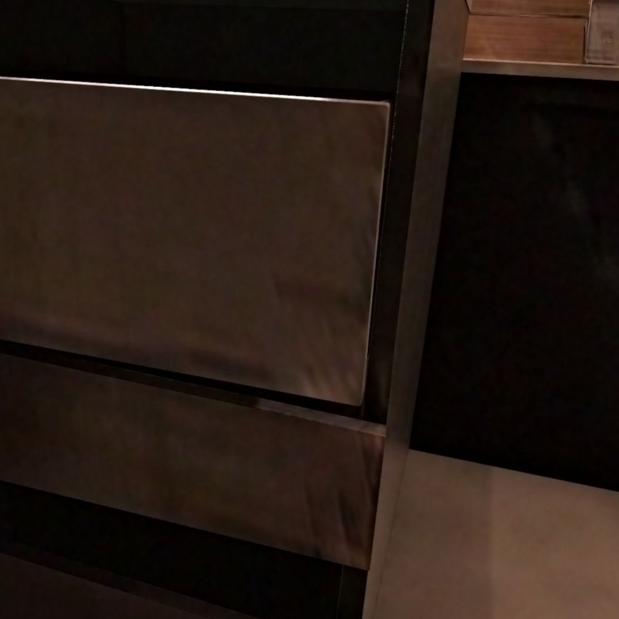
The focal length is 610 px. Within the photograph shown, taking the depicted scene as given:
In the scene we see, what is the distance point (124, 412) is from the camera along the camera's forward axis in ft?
1.861

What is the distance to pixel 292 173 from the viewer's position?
0.276m

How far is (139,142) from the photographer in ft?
0.954

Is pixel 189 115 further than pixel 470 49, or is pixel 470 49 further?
pixel 470 49

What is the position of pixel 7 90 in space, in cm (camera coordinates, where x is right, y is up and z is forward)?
(-15.2, 11.0, 30.0)

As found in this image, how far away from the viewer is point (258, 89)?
2.723 ft

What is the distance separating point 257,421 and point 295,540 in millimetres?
125

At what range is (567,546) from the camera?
1096mm

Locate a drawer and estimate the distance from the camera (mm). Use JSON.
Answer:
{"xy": [222, 178], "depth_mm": 286}

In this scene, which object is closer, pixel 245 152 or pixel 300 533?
pixel 245 152

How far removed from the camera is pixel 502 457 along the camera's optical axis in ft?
4.212

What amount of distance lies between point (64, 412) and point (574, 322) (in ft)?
3.019

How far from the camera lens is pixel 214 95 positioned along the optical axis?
273 millimetres

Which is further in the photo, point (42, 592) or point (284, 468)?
point (42, 592)

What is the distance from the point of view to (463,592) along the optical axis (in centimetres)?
98.5

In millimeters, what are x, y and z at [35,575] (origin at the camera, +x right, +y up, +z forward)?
(-308, -299, 686)

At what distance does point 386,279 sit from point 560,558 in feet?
2.719

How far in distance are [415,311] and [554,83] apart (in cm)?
56.8
